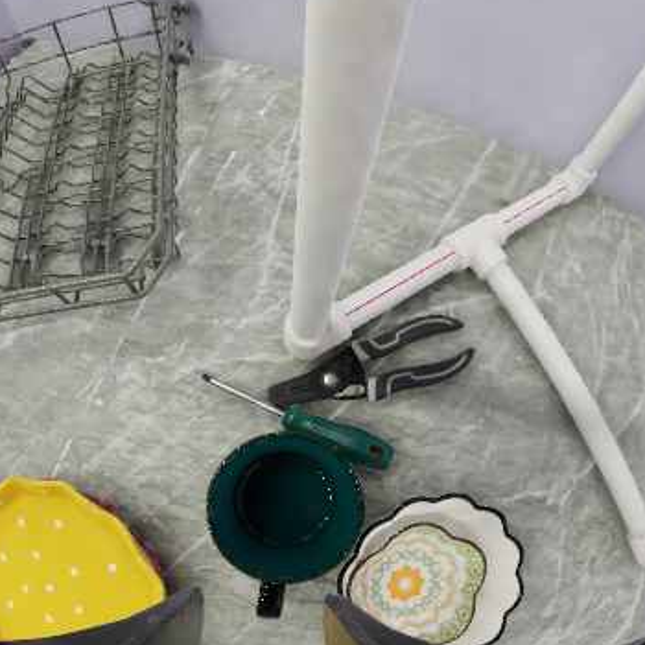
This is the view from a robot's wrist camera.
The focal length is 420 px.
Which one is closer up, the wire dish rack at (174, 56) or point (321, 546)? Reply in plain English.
Point (321, 546) sits closer.
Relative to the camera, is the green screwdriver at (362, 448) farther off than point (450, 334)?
No
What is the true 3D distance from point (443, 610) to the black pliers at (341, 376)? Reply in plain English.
Close to 20.4 cm.
